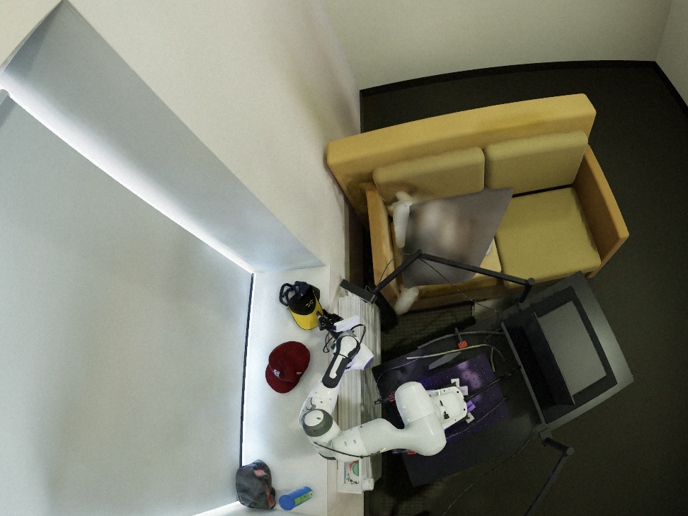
Next: point (602, 329) or point (413, 161), which is closer to the camera?
Answer:
point (602, 329)
What's the z-distance of the maroon cap near (277, 374) from the camera (m)? Just the number.
Answer:
1.58
Which one is farther, camera-wise: point (269, 240) or point (509, 299)?
Answer:
point (509, 299)
